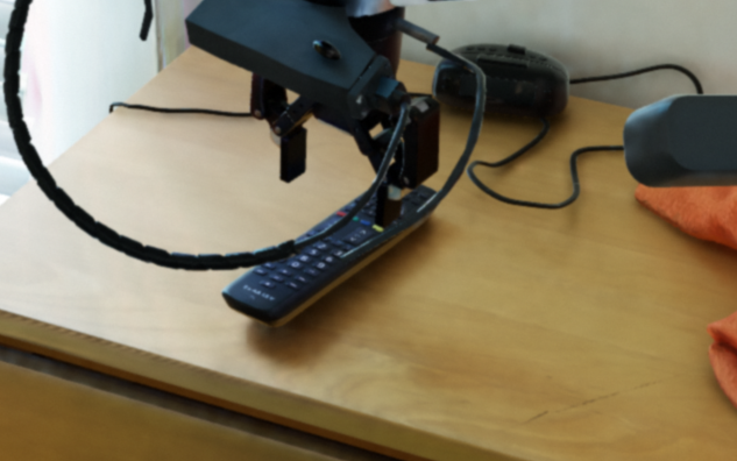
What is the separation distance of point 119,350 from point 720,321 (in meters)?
0.41

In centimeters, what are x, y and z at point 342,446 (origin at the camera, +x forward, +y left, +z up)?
(139.2, 1.7, -14.6)

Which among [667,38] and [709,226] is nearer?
[709,226]

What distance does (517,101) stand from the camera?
5.498 feet

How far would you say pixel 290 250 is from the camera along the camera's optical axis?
1234mm

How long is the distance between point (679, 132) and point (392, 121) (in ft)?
2.12

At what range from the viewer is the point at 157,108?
5.542 ft

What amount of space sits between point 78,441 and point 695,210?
481mm

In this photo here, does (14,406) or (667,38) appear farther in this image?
(667,38)

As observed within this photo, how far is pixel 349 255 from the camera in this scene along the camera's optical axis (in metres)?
1.25

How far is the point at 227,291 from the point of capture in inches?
55.70

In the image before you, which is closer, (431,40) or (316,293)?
(431,40)

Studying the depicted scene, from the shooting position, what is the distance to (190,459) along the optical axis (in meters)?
1.44

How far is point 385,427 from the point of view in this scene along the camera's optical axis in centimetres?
134.4

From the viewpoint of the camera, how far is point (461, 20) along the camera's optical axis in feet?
5.79

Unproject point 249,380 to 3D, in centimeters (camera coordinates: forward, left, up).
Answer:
(137.6, 7.9, -10.0)
